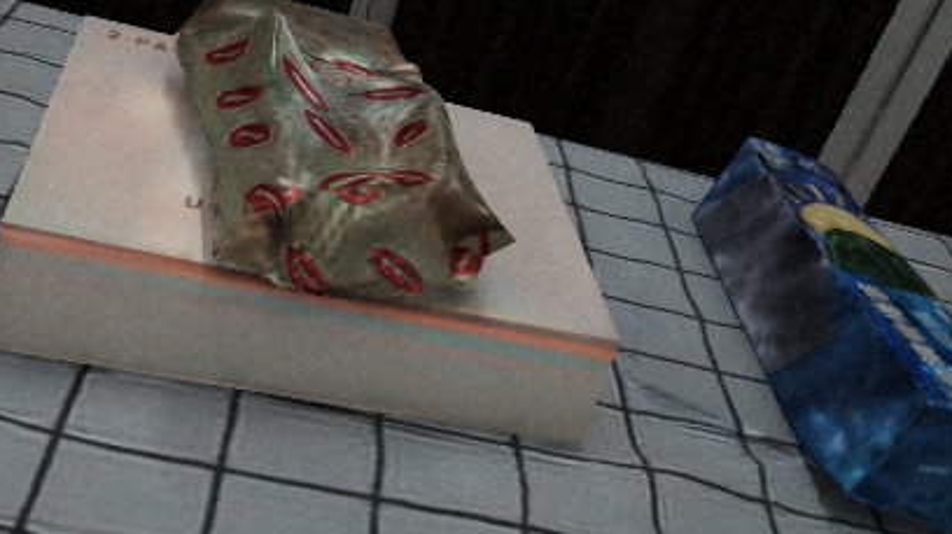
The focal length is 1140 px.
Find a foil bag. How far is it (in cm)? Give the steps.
Pixel: (323, 99)
Edges: (212, 162), (449, 119)
Apparent size = sqrt((449 - 212)^2 + (162 - 119)^2) = 241 px
Physical size: about 8.2 cm
Depth = focal length * physical size / apparent size = 1140 * 8.2 / 241 = 38.8 cm
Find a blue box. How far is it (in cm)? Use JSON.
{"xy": [801, 232], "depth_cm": 49.5}
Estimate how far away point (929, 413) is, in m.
0.385
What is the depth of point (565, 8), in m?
1.028
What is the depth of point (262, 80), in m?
0.391
